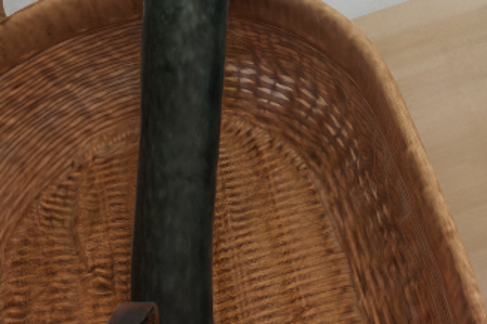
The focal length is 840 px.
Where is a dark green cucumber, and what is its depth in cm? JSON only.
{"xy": [188, 43], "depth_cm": 37.7}
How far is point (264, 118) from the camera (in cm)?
45.7
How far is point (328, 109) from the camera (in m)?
0.432
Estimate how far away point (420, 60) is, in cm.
47.4
